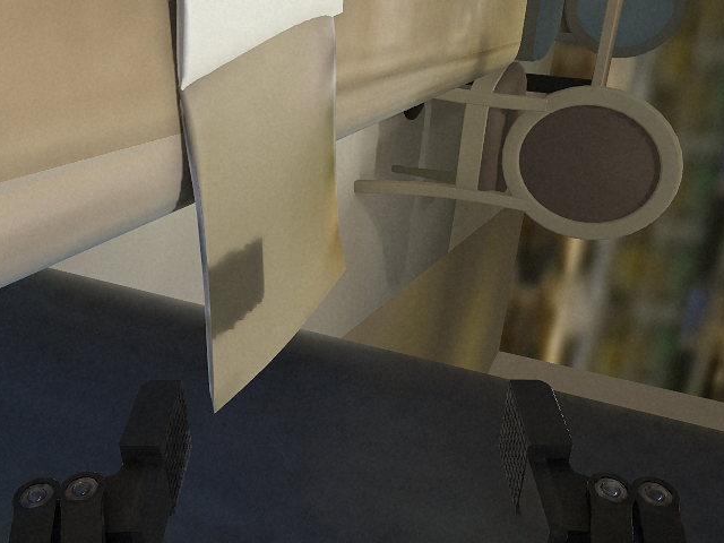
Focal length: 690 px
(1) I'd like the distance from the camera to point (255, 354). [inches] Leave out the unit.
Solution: 7.4
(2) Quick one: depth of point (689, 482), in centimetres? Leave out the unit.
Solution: 21.9
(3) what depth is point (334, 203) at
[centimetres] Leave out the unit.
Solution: 21.2
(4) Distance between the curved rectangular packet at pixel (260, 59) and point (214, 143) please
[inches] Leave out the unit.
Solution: 0.9
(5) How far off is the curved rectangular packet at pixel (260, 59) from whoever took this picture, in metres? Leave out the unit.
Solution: 0.154
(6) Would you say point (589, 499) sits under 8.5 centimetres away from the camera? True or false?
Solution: false
